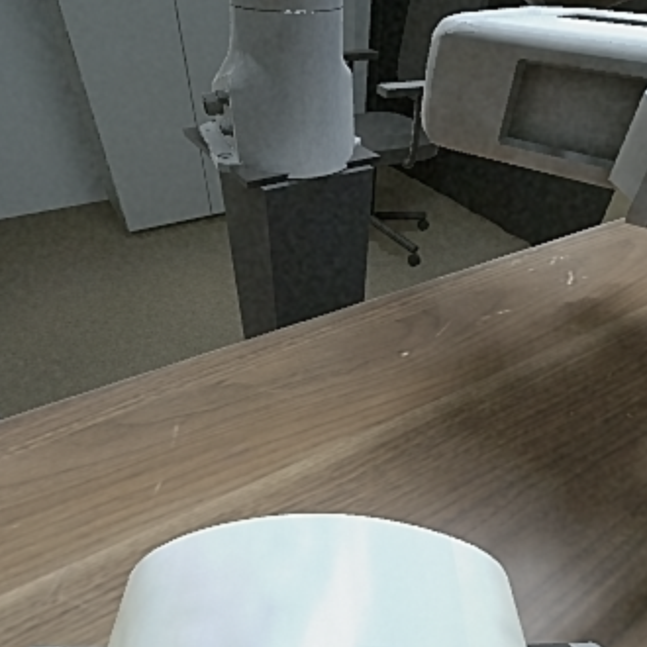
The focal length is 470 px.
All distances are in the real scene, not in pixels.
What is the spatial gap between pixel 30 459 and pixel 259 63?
16.77 inches

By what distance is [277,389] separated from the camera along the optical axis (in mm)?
281

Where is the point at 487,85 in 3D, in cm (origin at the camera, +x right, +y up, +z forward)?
(5.2, 7.0, 16.0)

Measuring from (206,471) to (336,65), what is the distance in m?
0.452

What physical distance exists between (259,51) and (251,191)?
0.418 feet

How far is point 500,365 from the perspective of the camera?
11.75 inches

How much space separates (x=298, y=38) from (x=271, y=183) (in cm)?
12.9

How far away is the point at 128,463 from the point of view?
0.236 m

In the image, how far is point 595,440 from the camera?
247 millimetres

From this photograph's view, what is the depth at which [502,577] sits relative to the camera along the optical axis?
0.065 meters

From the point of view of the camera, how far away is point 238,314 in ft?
6.119

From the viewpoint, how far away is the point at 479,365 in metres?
0.299

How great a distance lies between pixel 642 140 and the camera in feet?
0.401

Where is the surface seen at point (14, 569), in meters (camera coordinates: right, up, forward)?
(-0.132, -0.108, 0.190)

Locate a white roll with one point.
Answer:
(340, 624)
